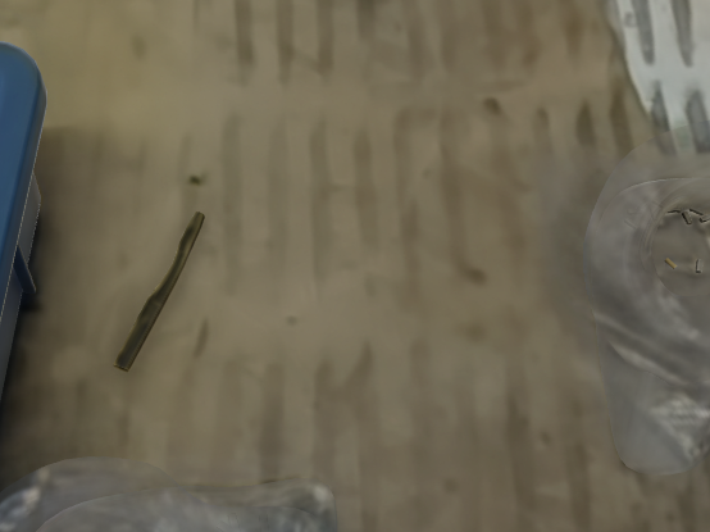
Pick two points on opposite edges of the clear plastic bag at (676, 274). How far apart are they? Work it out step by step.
Actual span ~ 13.1 cm
Edges: (676, 128), (676, 473)
Span in the image = 473 - 128 = 345 px
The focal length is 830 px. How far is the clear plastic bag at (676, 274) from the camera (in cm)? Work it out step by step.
Depth = focal length * actual span / span in the image = 830 * 13.1 / 345 = 31.5 cm
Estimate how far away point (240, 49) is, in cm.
39.5
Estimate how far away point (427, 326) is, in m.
0.338
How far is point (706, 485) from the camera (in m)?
0.312
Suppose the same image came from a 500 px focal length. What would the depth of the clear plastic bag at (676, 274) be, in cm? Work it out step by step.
Depth = focal length * actual span / span in the image = 500 * 13.1 / 345 = 19.0 cm
